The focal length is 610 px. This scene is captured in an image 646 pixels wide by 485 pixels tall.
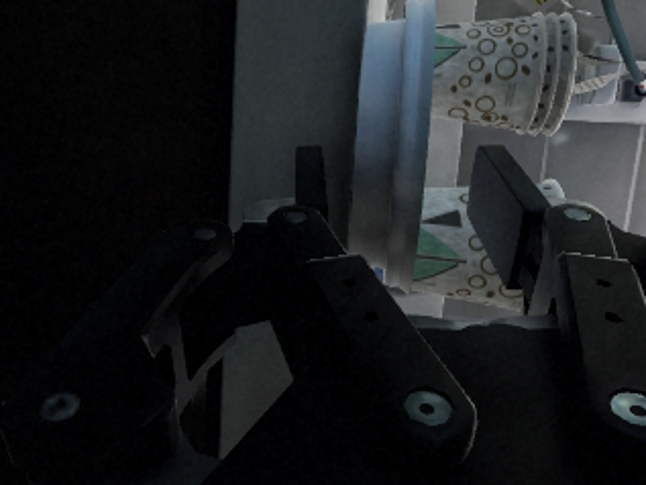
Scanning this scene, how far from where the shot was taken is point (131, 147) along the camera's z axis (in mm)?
191

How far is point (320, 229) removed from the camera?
12.0 cm

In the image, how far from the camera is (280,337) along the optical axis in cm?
12.8

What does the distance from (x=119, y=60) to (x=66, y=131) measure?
29mm

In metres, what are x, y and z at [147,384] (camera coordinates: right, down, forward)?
(-0.024, 0.020, 0.083)

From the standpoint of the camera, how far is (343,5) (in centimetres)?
17.8

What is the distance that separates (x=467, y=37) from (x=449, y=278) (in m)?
0.185

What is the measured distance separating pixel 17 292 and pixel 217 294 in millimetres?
118

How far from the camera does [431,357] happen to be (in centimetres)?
8.4

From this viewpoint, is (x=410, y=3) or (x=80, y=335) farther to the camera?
(x=410, y=3)

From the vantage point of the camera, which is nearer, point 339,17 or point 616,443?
point 616,443

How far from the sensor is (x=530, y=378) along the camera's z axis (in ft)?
0.300

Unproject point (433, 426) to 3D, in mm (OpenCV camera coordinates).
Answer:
(13, 22, 74)

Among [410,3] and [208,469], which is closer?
[208,469]

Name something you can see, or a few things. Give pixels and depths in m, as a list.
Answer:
- white lid (384,143): 0.161 m

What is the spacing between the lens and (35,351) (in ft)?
0.682

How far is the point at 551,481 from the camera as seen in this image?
75 mm

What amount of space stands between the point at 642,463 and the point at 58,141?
182 millimetres
